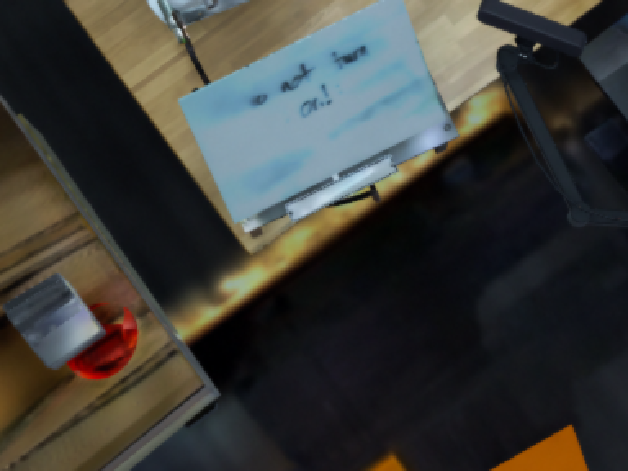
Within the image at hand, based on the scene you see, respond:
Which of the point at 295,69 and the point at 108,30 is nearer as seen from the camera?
the point at 295,69

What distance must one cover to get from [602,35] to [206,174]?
743mm

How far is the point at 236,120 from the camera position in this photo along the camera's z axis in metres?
4.321

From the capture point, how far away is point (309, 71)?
431.2 cm

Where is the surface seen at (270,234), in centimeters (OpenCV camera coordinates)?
(-7.6, -0.1, 467.0)

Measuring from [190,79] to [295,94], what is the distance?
0.421 m

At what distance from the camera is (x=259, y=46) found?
4709 mm

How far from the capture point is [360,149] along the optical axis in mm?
4458

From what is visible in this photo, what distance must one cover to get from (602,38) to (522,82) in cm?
48.5

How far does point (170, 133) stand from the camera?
4.694 meters

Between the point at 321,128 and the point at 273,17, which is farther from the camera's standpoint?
the point at 273,17

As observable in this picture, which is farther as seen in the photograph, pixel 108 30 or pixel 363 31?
pixel 108 30

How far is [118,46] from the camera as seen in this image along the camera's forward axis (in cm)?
471.4

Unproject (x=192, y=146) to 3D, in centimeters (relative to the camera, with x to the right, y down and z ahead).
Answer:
(-21.5, -15.8, 469.1)

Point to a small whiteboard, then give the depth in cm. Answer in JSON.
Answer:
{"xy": [300, 130], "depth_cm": 438.3}

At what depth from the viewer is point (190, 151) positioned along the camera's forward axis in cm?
469.0

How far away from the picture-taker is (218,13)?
471.7 cm

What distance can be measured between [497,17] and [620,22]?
24.03 inches
